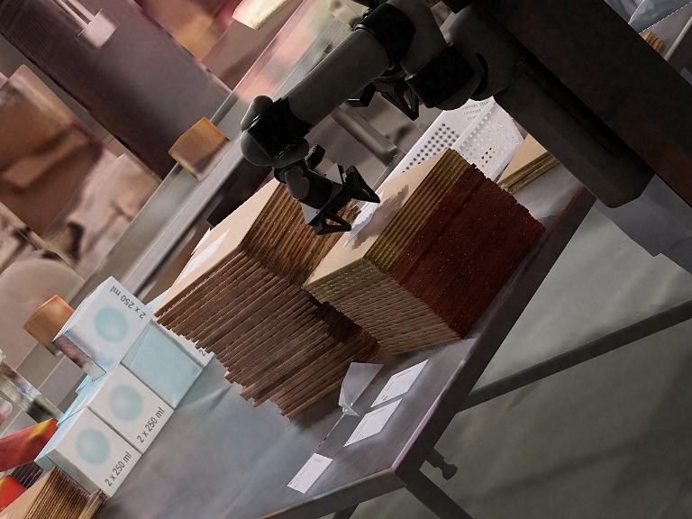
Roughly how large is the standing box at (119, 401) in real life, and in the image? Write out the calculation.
Real size ≈ 17.8 cm
Edges: (96, 385), (159, 430)
Size in the image = sqrt((159 - 96)^2 + (430 - 385)^2) = 77 px
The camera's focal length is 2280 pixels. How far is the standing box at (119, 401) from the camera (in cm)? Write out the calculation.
Distance = focal length * real size / size in the image = 2280 * 17.8 / 77 = 527.1 cm
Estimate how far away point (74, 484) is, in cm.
516.6
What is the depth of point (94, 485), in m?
5.175
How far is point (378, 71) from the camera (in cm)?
353.6
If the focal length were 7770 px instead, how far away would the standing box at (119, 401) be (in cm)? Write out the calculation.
Distance = focal length * real size / size in the image = 7770 * 17.8 / 77 = 1796.2 cm
